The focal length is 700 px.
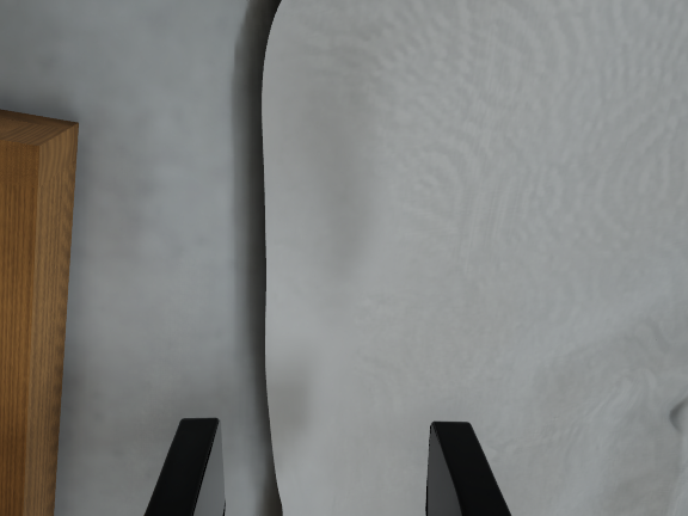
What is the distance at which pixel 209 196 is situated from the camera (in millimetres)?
157

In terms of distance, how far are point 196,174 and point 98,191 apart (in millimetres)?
22

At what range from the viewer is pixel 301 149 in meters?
0.145

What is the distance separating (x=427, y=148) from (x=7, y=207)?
8.4cm

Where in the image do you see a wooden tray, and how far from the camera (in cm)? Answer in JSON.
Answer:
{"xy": [29, 274], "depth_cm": 13.4}

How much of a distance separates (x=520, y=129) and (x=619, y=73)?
0.022 m

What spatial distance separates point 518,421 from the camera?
17.4cm

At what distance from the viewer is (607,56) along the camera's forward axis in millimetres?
143

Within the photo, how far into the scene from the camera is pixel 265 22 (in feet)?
0.475

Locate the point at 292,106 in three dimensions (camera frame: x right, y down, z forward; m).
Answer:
(-0.011, -0.031, 0.142)

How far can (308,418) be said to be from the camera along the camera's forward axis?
169mm

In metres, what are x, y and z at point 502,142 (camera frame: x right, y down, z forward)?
(0.033, -0.024, 0.148)

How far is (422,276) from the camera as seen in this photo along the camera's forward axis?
159 millimetres

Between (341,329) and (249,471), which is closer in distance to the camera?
(341,329)

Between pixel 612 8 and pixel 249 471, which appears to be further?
pixel 249 471

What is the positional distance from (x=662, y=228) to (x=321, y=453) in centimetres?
9.4

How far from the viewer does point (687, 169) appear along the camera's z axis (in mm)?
154
